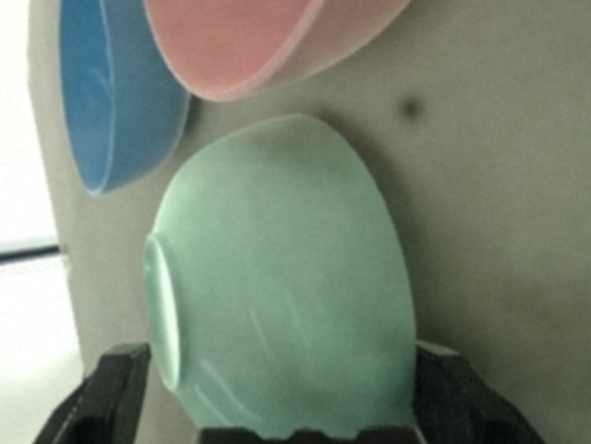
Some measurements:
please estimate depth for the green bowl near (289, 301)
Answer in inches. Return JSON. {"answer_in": 5.5}
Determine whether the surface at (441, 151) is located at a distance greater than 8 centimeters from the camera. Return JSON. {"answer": true}
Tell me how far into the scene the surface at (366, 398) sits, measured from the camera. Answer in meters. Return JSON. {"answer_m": 0.147}
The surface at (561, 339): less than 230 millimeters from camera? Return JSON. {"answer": true}
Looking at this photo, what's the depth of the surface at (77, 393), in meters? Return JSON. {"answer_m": 0.123}
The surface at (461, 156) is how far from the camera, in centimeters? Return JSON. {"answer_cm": 14.7}
